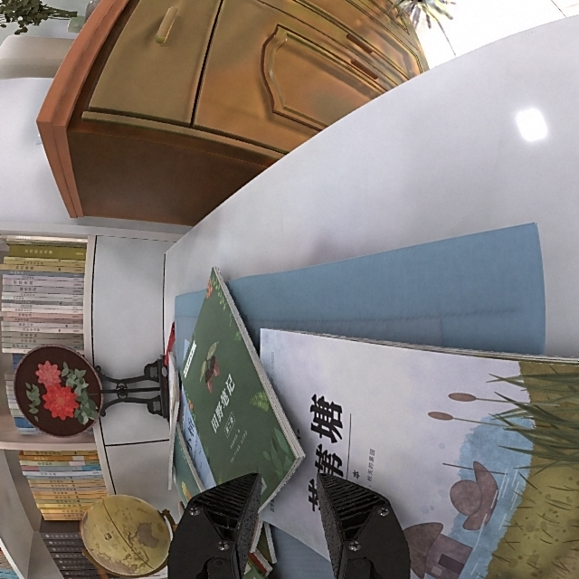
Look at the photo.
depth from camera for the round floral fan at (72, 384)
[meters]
0.468 meters or so.
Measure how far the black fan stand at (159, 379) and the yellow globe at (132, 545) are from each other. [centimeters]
~37.7 centimeters
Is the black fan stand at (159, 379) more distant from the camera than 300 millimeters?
Yes.
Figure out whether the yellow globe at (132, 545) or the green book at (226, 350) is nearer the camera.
The green book is in front.
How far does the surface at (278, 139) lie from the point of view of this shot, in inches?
That's 14.6 inches.
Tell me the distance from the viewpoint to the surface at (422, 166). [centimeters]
That's 12.5 centimeters.
